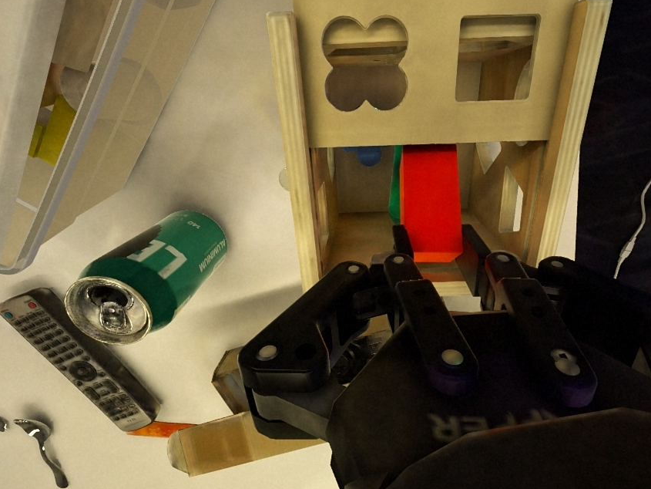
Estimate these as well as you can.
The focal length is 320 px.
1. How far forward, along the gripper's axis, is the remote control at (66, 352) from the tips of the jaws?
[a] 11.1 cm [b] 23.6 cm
a
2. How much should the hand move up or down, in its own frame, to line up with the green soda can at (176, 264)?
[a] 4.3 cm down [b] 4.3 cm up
a
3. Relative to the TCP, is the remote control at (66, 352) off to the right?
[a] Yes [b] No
b
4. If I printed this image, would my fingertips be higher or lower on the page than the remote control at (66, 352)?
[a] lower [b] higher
b
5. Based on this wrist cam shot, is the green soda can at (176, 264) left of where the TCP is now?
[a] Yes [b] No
a
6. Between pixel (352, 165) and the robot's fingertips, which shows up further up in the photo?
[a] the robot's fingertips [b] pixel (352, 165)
b
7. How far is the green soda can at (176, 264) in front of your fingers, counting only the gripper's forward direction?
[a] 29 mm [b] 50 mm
b
